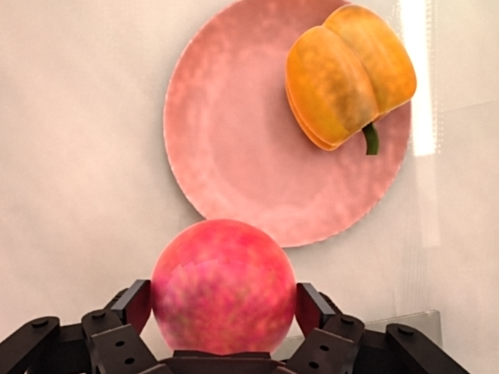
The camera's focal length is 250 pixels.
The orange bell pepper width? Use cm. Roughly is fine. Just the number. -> 8
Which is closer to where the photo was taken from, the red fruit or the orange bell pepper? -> red fruit
